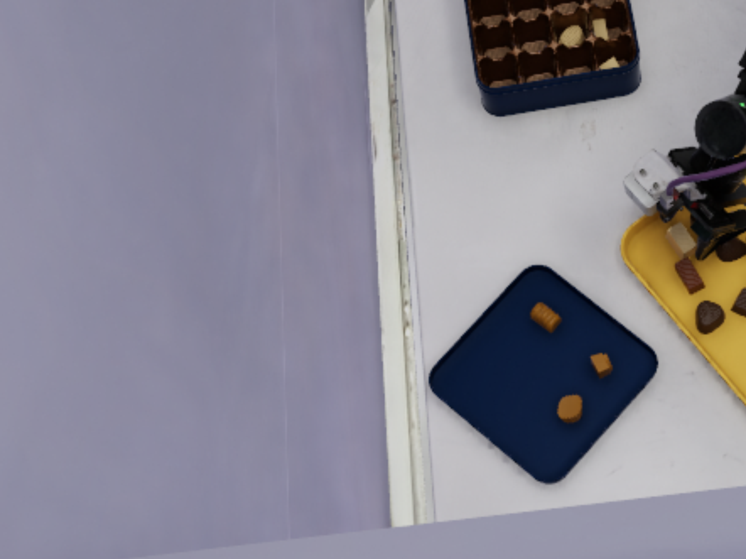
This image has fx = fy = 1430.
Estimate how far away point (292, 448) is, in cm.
112.5
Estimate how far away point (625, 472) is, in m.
1.49
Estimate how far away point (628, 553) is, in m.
0.64
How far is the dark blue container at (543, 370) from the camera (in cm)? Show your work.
Physical span ~ 18.8 cm
Endpoints: (485, 437), (600, 307)
Apparent span = sqrt((600 - 485)**2 + (437 - 307)**2) = 174 px
Depth = focal length * physical span / apparent span = 1430 * 18.8 / 174 = 154.5 cm
